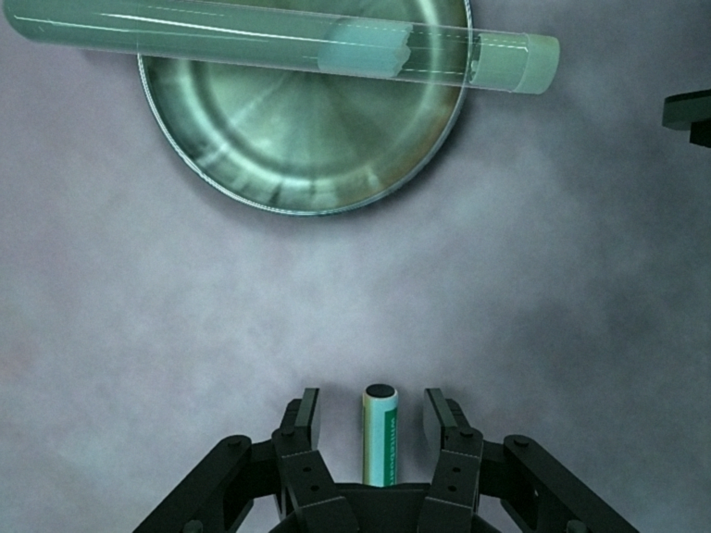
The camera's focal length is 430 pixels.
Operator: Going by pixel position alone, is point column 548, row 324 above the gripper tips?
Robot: Yes.
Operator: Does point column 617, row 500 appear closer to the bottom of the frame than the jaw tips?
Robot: Yes.
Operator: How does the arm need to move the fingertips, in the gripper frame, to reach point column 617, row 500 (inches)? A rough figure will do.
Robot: Right by 5 in, down by 2 in, forward by 0 in.
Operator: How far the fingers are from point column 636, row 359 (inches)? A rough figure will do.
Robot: 5 in.
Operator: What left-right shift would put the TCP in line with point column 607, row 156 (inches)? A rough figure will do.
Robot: Right by 4 in.
